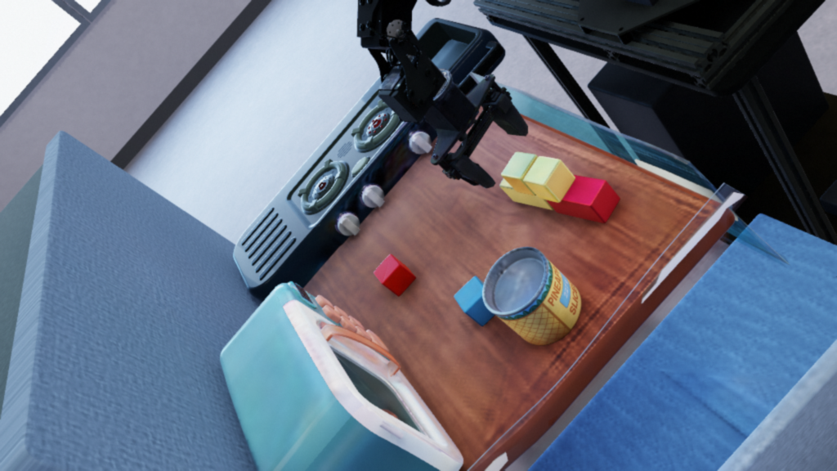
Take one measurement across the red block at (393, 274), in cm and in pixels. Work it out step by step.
Physical size ≈ 4.1 cm
Edges: (381, 263), (407, 287)
Apparent size = sqrt((407 - 381)^2 + (287 - 263)^2) = 35 px
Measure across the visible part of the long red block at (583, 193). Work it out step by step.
Physical size ≈ 3.9 cm
Edges: (578, 217), (587, 177)
Apparent size = sqrt((587 - 578)^2 + (217 - 177)^2) = 41 px
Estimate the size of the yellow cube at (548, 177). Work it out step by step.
Physical size ≈ 4.0 cm
Edges: (531, 166), (567, 190)
Apparent size = sqrt((567 - 531)^2 + (190 - 166)^2) = 43 px
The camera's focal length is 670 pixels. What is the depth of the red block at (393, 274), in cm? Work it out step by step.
Distance = focal length * physical size / apparent size = 670 * 4.1 / 35 = 78.5 cm
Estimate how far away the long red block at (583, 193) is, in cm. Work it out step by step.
Distance = focal length * physical size / apparent size = 670 * 3.9 / 41 = 63.7 cm
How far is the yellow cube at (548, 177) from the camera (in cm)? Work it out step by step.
Distance = focal length * physical size / apparent size = 670 * 4.0 / 43 = 62.3 cm
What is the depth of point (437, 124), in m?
0.624
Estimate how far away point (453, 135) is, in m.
0.610
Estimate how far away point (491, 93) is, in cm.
62.5
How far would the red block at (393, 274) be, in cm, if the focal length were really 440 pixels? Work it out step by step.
Distance = focal length * physical size / apparent size = 440 * 4.1 / 35 = 51.5 cm
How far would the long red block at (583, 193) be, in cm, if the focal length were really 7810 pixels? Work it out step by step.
Distance = focal length * physical size / apparent size = 7810 * 3.9 / 41 = 742.9 cm
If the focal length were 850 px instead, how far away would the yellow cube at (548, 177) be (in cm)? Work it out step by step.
Distance = focal length * physical size / apparent size = 850 * 4.0 / 43 = 79.1 cm
